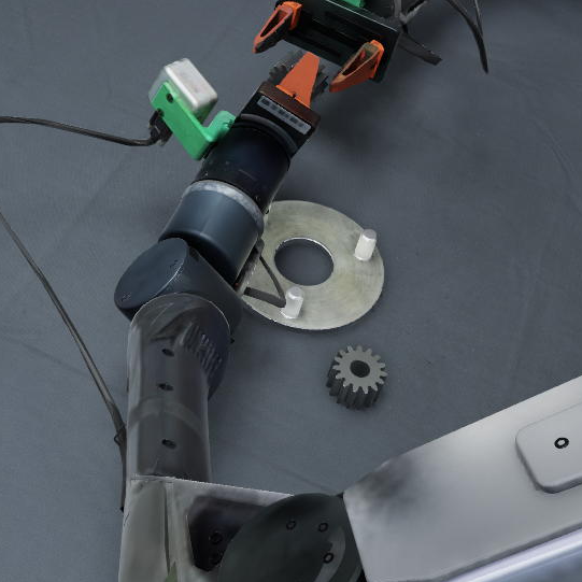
Question: please estimate depth for point (415, 65)
A) 620mm
B) 359mm
C) 1073mm
D) 208mm
Answer: C

Question: please estimate depth for the gear @ (346, 379)
A) 793mm
B) 236mm
C) 529mm
D) 353mm
Answer: A

Question: please estimate depth for point (357, 549)
A) 415mm
B) 217mm
C) 114mm
D) 60mm
Answer: A

Question: please estimate depth for point (286, 548)
A) 1137mm
B) 700mm
C) 265mm
D) 431mm
Answer: D

Question: please estimate depth for point (556, 55)
A) 1123mm
B) 1903mm
Answer: A

Question: please estimate depth for point (226, 243)
A) 1244mm
B) 684mm
Answer: B

Question: Give the depth of point (454, 344) relative to the camera.
A) 1658mm
B) 863mm
Answer: B

